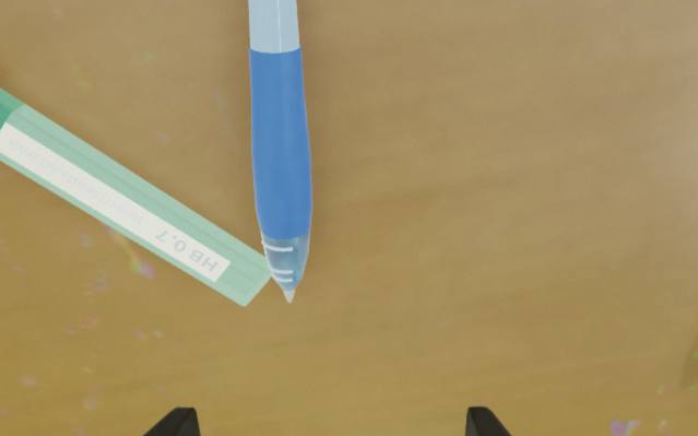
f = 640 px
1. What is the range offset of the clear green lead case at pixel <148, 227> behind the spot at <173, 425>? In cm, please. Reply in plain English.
My estimate is 4.4 cm.
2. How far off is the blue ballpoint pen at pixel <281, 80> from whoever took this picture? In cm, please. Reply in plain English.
It's 11.3 cm away.
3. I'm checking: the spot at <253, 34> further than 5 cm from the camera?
Yes.
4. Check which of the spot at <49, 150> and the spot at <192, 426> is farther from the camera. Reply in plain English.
I'd go with the spot at <49, 150>.
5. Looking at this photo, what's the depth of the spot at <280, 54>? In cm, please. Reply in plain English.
Estimated at 11.1 cm.
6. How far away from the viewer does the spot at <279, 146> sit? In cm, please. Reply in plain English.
The camera is 11.8 cm from the spot at <279, 146>.
